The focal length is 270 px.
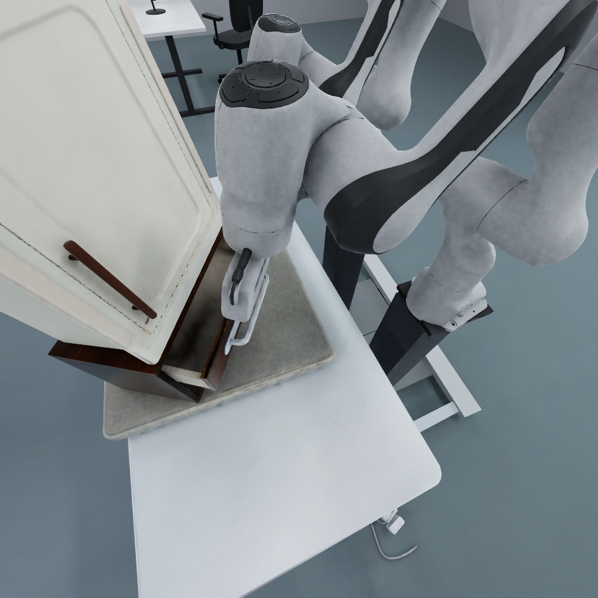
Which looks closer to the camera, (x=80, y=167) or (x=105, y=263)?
(x=80, y=167)

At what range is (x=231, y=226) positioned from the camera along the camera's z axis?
30.6 centimetres

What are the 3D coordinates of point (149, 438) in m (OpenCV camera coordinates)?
(-0.328, 0.304, 0.612)

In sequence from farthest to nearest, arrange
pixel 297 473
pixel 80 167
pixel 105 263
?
pixel 297 473 > pixel 105 263 > pixel 80 167

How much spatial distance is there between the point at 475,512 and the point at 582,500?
0.493 meters

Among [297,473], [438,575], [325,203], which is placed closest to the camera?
[325,203]

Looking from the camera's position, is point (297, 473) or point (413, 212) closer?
point (413, 212)

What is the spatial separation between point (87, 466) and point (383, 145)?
5.836 feet

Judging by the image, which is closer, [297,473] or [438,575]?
[297,473]

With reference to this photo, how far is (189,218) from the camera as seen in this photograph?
48.1 centimetres

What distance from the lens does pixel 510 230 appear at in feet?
1.467

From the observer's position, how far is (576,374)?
1510 millimetres

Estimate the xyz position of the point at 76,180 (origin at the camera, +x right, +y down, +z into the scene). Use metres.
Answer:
(-0.236, -0.127, 0.292)

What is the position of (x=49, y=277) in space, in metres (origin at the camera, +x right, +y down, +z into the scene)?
(-0.244, -0.023, 0.272)

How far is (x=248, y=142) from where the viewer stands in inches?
8.53

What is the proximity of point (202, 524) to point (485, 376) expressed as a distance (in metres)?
1.565

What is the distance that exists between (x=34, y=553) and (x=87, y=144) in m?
1.715

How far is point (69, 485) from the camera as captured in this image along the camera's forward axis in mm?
1283

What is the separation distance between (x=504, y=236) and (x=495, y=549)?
1.403m

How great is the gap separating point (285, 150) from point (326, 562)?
1497 millimetres

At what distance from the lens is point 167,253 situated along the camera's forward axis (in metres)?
0.433

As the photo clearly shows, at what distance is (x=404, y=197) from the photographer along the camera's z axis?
229mm

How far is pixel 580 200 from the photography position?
0.399 meters
